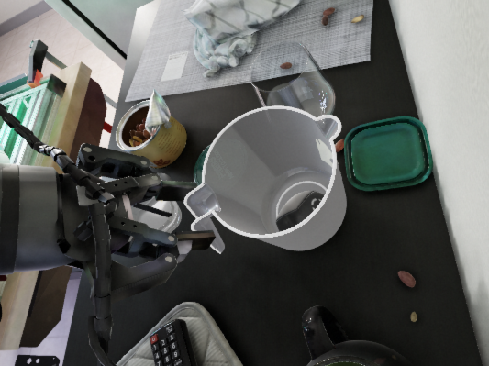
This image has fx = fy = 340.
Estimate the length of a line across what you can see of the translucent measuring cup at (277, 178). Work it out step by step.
Actual size ≈ 13.3 cm
Edge pixels: (201, 181), (341, 176)
Size in pixels = √((341 - 201)² + (181 - 176)²) = 140 px
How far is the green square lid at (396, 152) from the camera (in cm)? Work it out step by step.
Actual size ≈ 9.2 cm
Edge pixels: (345, 161), (430, 147)
Size in pixels = √((430 - 345)² + (161 - 147)²) = 86 px
Depth = focal length × actual size / size in pixels = 340 × 9.2 / 86 = 36.4 cm
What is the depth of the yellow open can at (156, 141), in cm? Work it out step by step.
Actual size ≈ 10.6 cm
Edge pixels: (130, 109), (174, 162)
Size in pixels = √((174 - 130)² + (162 - 109)²) = 69 px
Depth = focal length × actual size / size in pixels = 340 × 10.6 / 69 = 52.2 cm
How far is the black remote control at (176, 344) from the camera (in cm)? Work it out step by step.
Actual size ≈ 4.4 cm
Edge pixels: (152, 351), (190, 341)
Size in pixels = √((190 - 152)² + (351 - 341)²) = 39 px
Depth = focal length × actual size / size in pixels = 340 × 4.4 / 39 = 38.4 cm
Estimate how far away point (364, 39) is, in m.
0.468
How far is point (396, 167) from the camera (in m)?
0.378
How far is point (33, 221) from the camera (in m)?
0.215
